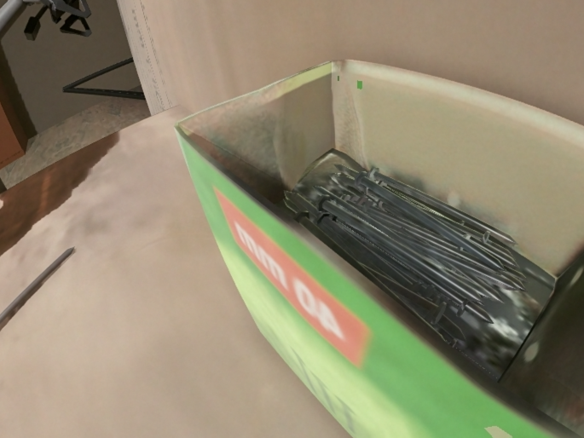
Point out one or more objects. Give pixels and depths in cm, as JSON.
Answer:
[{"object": "loose steel nail", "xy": [3, 316], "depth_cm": 12.2}, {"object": "green nail box", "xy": [557, 223], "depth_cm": 5.3}]

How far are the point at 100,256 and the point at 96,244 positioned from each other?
0.034 ft

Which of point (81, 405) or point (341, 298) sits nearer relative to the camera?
point (341, 298)

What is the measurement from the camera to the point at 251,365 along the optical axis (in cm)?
10.2

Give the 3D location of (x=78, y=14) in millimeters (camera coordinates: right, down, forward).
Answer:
(-434, -419, 540)

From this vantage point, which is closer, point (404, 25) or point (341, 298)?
point (341, 298)

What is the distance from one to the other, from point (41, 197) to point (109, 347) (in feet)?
0.54

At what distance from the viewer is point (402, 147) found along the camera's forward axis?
8.1 centimetres

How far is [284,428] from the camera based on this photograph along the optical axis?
0.09m

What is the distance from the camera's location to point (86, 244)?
160mm

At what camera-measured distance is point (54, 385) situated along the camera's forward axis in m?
0.10

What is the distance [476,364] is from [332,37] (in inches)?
3.93

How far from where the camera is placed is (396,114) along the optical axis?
7.7 centimetres

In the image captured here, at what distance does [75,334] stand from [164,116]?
21.7cm

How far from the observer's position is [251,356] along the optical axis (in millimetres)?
105

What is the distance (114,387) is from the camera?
99 millimetres

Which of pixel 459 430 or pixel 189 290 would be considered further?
pixel 189 290

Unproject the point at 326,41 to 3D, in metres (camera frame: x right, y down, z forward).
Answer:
(0.011, -0.059, 0.106)
